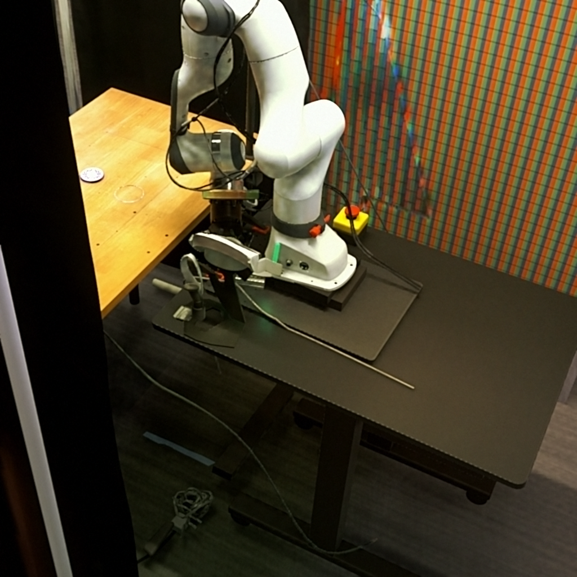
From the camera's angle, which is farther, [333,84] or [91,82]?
[91,82]

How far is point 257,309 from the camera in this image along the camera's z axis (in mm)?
2011

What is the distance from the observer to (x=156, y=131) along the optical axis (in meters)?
2.56

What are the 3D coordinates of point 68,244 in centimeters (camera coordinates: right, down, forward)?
(-35.5, -7.0, 137.2)

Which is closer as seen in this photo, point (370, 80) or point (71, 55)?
point (370, 80)

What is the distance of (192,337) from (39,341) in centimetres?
46.8

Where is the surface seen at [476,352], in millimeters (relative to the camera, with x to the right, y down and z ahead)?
(434, 147, 1961)

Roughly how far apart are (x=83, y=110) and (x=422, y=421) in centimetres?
149.6

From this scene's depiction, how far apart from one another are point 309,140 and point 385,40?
790mm

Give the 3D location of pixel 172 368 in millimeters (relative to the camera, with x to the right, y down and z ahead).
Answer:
(-412, 282, 3011)

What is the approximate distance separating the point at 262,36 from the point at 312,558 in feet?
4.94

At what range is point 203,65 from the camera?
187.9 cm

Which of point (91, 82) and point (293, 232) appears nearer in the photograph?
point (293, 232)

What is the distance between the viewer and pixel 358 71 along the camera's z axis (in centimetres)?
255.0

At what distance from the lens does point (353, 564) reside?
7.747ft

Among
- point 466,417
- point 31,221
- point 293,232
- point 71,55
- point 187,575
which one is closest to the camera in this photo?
point 31,221

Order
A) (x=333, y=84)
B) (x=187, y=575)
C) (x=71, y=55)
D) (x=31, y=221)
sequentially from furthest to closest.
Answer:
(x=71, y=55)
(x=333, y=84)
(x=187, y=575)
(x=31, y=221)

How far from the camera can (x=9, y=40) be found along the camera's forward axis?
115.0 cm

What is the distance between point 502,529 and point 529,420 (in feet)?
2.97

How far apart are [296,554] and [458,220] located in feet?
3.74

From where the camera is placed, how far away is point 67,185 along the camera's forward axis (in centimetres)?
129.4

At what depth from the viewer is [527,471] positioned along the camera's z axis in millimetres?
1715

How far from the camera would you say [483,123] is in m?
2.46
